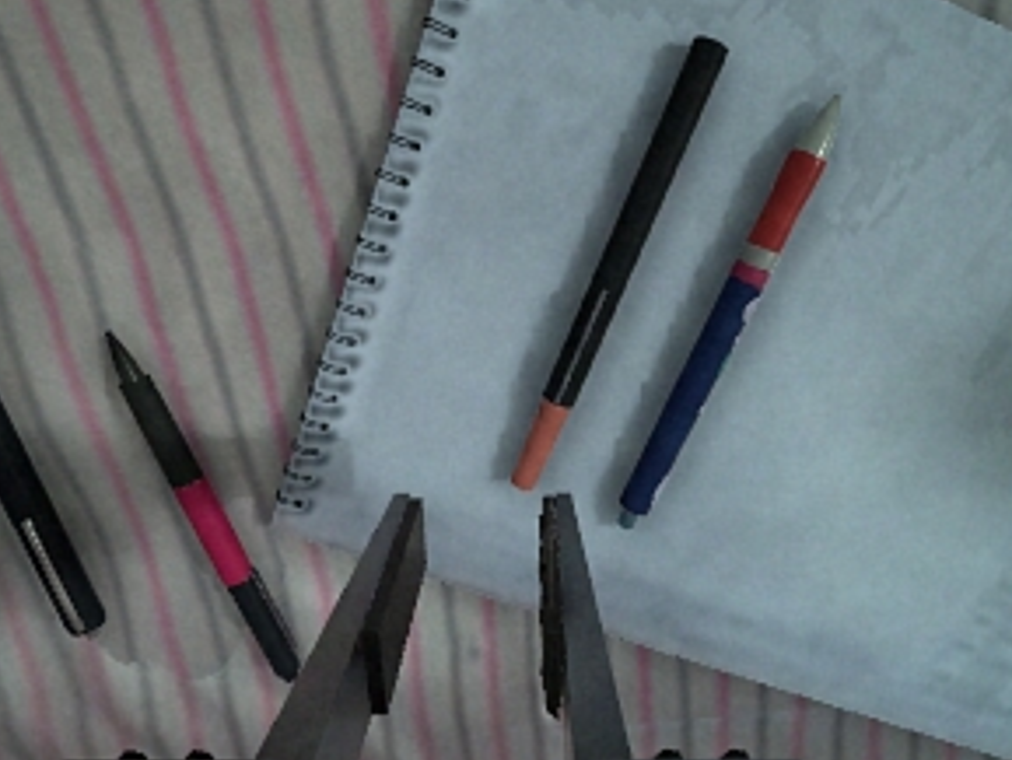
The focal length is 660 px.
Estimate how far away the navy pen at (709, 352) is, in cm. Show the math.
Actual size ≈ 13.6 cm
Edges: (622, 528), (839, 94)
Size in pixels = √((839 − 622)² + (528 − 94)²) = 485 px
Depth = focal length × actual size ÷ size in pixels = 660 × 13.6 ÷ 485 = 18.5 cm
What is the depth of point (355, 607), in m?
0.116
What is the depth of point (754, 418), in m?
0.207
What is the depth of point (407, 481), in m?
0.215
